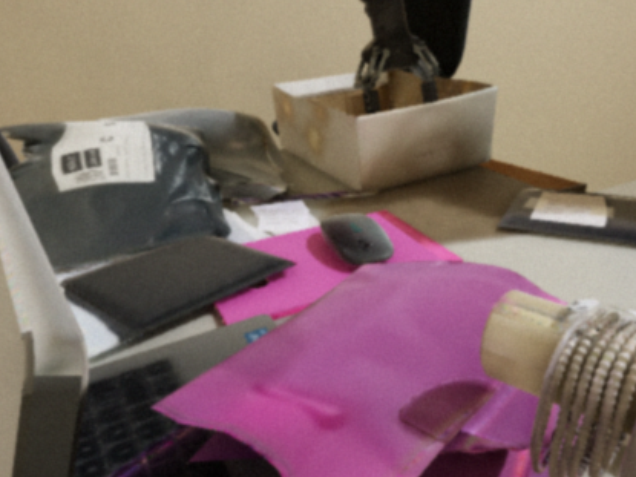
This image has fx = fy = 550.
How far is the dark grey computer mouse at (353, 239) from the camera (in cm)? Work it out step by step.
Actual size ~ 5.7 cm
Edges: (328, 244), (386, 234)
Size in the image = sqrt((386 - 328)**2 + (244 - 234)**2) = 59 px
Depth = focal length * actual size / size in the image = 550 * 5.7 / 59 = 53.1 cm
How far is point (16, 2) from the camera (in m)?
1.389
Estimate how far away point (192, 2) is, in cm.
157.4
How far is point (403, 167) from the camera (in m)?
0.738
